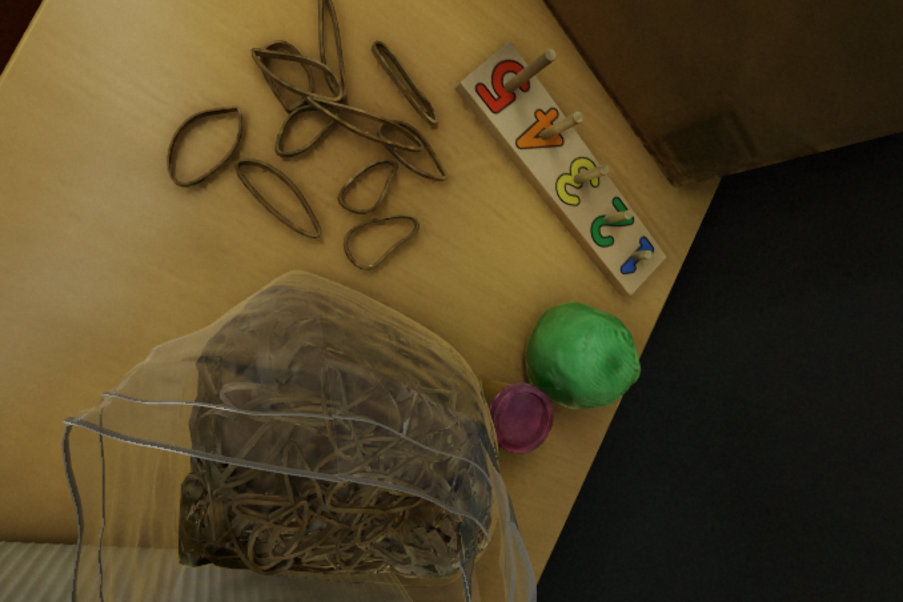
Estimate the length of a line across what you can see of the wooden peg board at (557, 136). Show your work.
Physical span ≈ 20.9 cm
Opposite edges: (492, 54), (660, 265)
Span in pixels = sqrt((660 - 492)^2 + (265 - 54)^2) = 270 px
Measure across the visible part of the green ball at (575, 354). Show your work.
Physical span ≈ 8.2 cm
Opposite edges: (531, 332), (633, 383)
Span in pixels = sqrt((633 - 531)^2 + (383 - 332)^2) = 114 px
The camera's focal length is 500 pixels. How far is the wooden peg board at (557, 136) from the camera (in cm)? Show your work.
Distance = focal length * physical span / span in pixels = 500 * 20.9 / 270 = 38.7 cm
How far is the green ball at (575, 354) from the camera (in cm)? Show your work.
Distance = focal length * physical span / span in pixels = 500 * 8.2 / 114 = 36.0 cm
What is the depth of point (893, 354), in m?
0.318
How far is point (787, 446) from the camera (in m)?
0.347
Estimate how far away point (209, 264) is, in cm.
30.3
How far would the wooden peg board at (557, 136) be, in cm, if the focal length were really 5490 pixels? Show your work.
Distance = focal length * physical span / span in pixels = 5490 * 20.9 / 270 = 425.0 cm
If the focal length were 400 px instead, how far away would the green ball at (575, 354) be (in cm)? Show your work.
Distance = focal length * physical span / span in pixels = 400 * 8.2 / 114 = 28.8 cm
